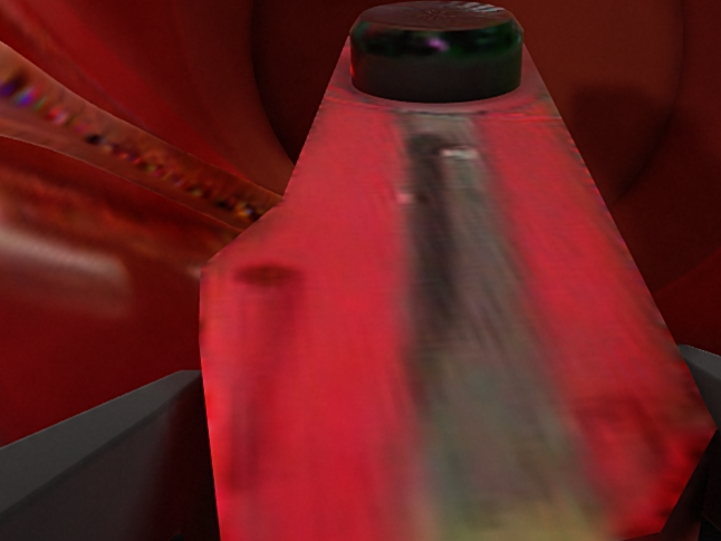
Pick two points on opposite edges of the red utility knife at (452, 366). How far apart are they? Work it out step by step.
Physical size ≈ 3.4 cm
Endpoints: (204, 394), (674, 342)
Size in pixels = √((674 - 204)² + (394 - 342)²) = 473 px
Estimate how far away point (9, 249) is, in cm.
15.3
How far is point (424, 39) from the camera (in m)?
0.124
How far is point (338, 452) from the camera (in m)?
0.060
